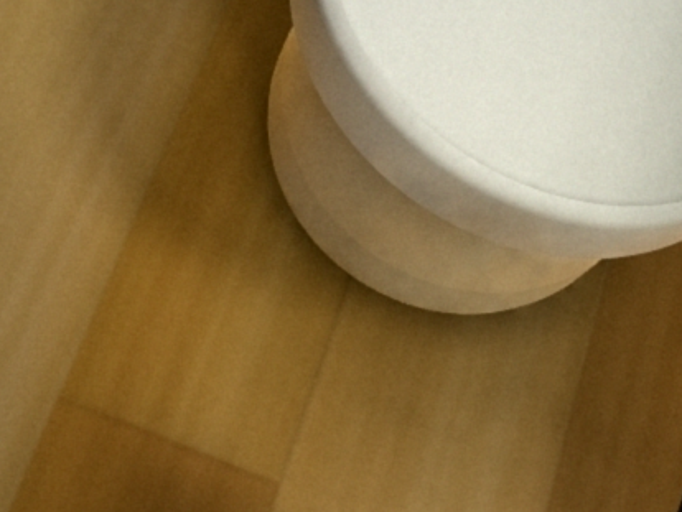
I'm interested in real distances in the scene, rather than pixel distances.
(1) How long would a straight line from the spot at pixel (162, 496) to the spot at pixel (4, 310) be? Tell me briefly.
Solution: The distance is about 29 mm.
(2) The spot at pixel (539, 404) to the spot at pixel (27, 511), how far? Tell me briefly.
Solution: It's about 64 mm.
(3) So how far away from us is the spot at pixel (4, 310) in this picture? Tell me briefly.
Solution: Roughly 160 mm from the viewpoint.
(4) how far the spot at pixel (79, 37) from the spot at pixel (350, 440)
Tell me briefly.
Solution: I get 62 mm.
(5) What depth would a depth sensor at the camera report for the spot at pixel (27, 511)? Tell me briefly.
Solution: 154 mm, roughly.
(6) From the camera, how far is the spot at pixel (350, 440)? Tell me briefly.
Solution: Roughly 165 mm from the viewpoint.
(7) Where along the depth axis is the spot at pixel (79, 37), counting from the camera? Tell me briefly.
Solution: Approximately 174 mm.
